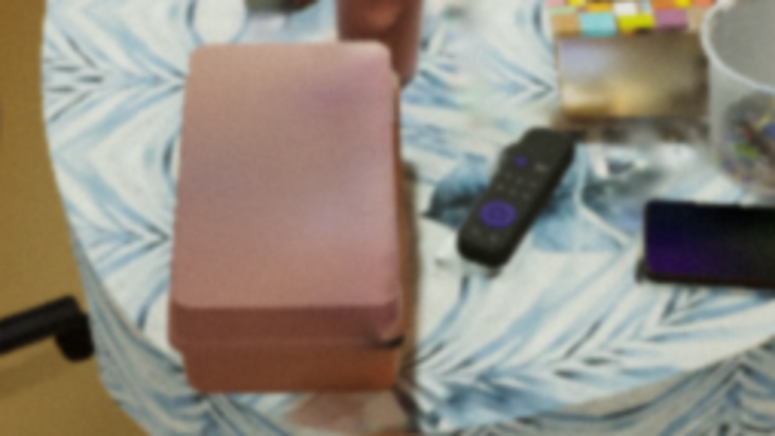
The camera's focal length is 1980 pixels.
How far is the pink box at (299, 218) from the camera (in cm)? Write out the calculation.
Physical size ≈ 15.1 cm
Edge pixels: (174, 218), (401, 218)
Apparent size = 401 - 174 = 227 px
Distance from the camera = focal length * physical size / apparent size = 1980 * 15.1 / 227 = 131.7 cm
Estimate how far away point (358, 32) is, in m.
1.48
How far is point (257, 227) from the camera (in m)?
1.31
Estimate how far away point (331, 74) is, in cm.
141.5
